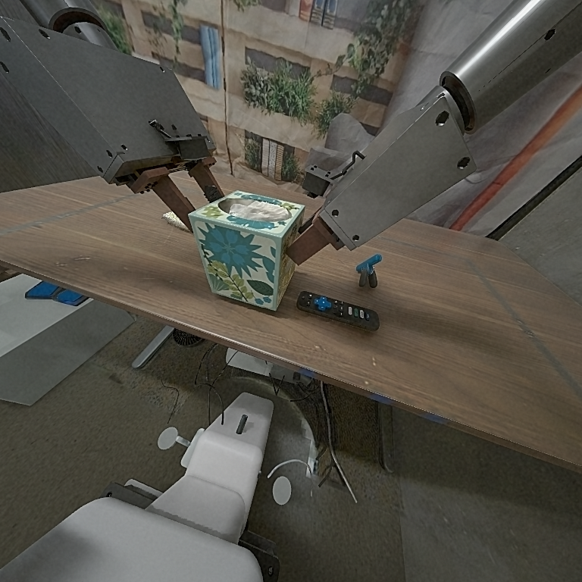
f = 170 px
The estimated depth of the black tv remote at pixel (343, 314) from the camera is 275 millimetres.
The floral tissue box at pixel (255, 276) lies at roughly 227 millimetres from the camera.
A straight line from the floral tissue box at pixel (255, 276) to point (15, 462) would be 1344 millimetres long.
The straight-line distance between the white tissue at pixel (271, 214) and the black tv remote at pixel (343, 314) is 185 millimetres.
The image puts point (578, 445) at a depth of 207 millimetres.
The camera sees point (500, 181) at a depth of 571 millimetres.
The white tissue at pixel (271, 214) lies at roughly 215 millimetres from the camera.
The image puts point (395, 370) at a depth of 243 millimetres.
